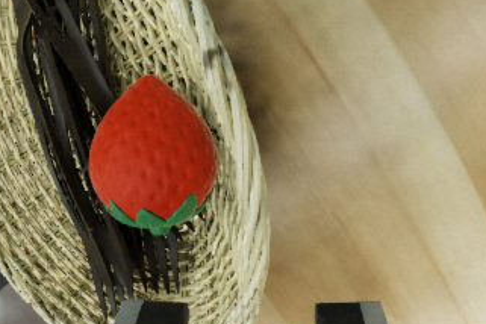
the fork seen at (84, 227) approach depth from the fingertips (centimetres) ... 7.5
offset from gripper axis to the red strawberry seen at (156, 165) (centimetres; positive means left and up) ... (+3.0, +2.1)
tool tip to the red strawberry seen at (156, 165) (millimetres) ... 58
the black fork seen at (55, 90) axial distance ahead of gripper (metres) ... 0.085
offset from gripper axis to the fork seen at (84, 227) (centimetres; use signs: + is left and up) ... (+7.5, -1.8)
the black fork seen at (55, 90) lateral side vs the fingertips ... left
